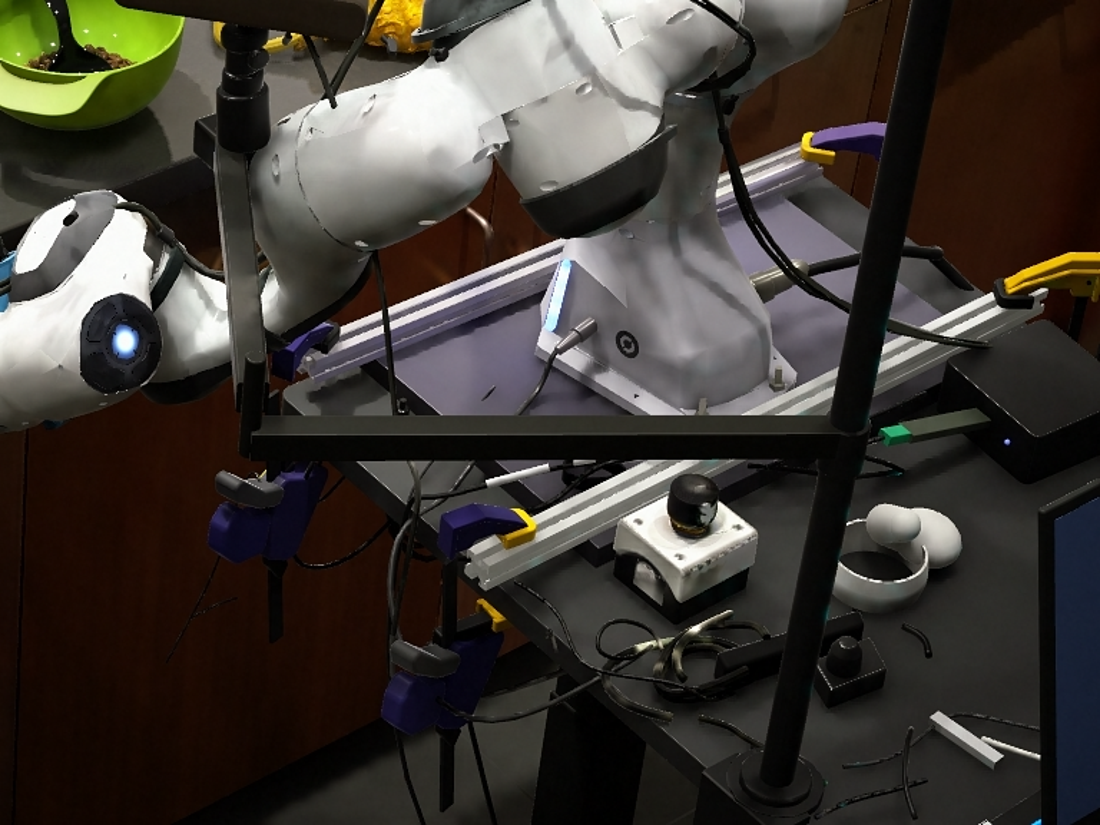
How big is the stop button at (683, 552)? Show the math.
Actual size ≈ 9.7 cm
Opposite edges: (636, 593), (733, 511)
Size in the image = √((733 - 636)² + (593 - 511)²) = 127 px
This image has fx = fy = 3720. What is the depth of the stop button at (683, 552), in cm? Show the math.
Depth = focal length × actual size / size in the image = 3720 × 9.7 / 127 = 284.1 cm
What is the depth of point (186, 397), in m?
2.759
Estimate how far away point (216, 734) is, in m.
3.581
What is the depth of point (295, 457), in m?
2.407
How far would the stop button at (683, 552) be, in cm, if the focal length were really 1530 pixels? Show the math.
Depth = focal length × actual size / size in the image = 1530 × 9.7 / 127 = 116.9 cm
